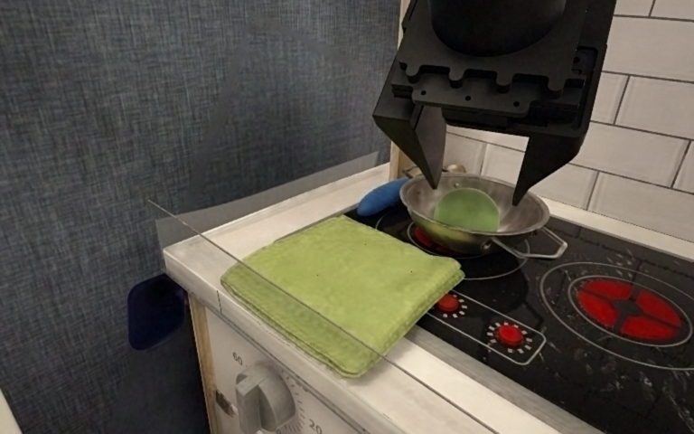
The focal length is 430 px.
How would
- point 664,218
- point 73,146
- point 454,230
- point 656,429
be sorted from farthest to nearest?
point 664,218
point 73,146
point 454,230
point 656,429

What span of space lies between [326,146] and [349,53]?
10.4cm

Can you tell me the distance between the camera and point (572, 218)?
0.352m

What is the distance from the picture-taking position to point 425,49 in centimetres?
19.7

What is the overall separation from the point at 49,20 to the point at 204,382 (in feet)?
0.912

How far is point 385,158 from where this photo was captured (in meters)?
0.594

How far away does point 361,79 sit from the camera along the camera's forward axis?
1.647 ft

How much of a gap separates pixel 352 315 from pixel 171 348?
0.285 m

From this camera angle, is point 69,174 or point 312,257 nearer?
point 312,257

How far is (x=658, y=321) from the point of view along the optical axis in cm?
23.5

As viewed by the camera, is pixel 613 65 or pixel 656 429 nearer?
pixel 656 429

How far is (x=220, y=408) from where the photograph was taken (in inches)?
13.05

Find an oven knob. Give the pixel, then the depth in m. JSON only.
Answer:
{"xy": [258, 390], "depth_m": 0.246}

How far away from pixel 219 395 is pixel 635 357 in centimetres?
26.7

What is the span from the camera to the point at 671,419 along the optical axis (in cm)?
18.0

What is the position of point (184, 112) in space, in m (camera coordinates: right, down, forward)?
(-0.133, -0.086, 0.355)

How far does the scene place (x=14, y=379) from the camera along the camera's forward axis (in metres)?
0.325

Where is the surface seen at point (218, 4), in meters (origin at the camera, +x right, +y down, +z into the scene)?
(-0.103, -0.170, 0.346)
